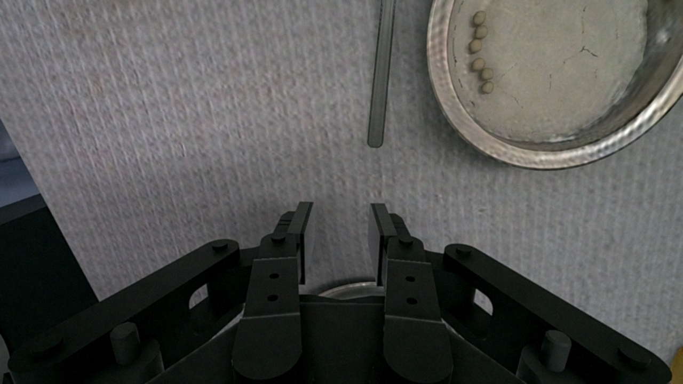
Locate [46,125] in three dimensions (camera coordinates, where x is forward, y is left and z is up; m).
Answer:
(0.206, 0.185, 0.042)

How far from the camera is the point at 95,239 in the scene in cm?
23.0

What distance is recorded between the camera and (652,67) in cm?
16.9

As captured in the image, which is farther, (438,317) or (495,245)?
(495,245)

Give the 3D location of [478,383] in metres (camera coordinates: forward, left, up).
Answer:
(0.062, -0.026, -0.036)

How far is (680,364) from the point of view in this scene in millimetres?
255

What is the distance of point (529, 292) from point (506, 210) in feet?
0.488

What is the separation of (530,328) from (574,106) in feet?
0.499

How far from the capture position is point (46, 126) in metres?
0.207

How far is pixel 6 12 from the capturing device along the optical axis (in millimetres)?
187

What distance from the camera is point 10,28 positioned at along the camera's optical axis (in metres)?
0.189

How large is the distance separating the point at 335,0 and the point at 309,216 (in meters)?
0.127

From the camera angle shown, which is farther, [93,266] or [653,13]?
[93,266]

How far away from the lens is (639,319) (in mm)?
250

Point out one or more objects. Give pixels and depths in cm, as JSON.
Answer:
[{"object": "steel bowl", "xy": [659, 72], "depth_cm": 16.6}, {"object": "smoky clear spoon", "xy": [381, 79], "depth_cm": 19.3}]

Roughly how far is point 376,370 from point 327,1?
187 millimetres

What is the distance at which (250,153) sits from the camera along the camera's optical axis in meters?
0.212

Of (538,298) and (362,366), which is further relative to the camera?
(538,298)
